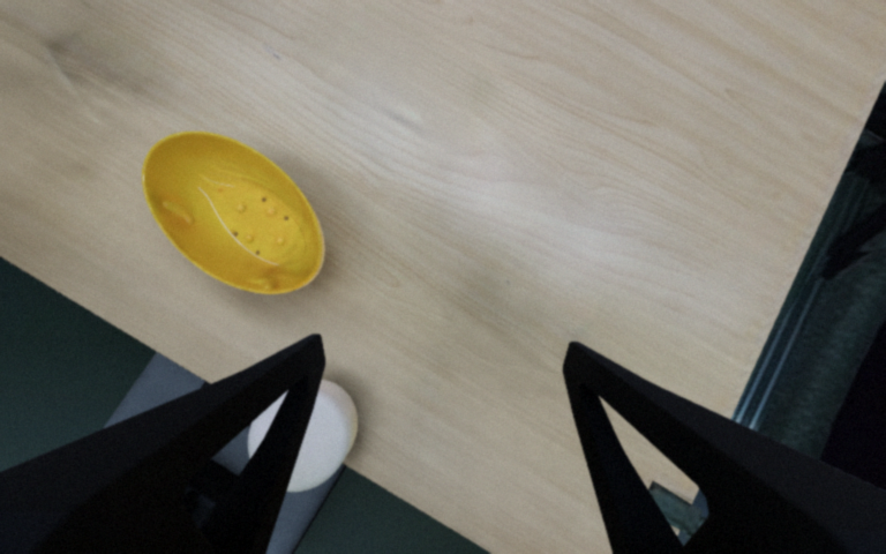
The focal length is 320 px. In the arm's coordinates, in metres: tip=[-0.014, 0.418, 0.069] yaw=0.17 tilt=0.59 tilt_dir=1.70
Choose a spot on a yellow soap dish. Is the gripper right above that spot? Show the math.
Yellow soap dish: at (269, 231)
Spot straight below the gripper: (437, 327)
Error right in the image ≈ -0.123 m
Error up in the image ≈ 0.066 m
Image right, in the arm's axes = (cos(yaw), sin(yaw)) = (cos(0.17), sin(0.17)) = (0.986, 0.169)
Image up, in the arm's axes = (-sin(yaw), cos(yaw)) = (-0.169, 0.986)
Move = error right × image right + error up × image up = -0.123 × (0.986, 0.169) + 0.066 × (-0.169, 0.986) = (-0.132, 0.044) m
New position = tip + move = (-0.014, 0.418) + (-0.132, 0.044) = (-0.146, 0.462) m
Length of the move = √((-0.132)² + 0.044²) = 0.139 m
Lined up (within 0.02 m)? 0.139 ≥ 0.02, so no
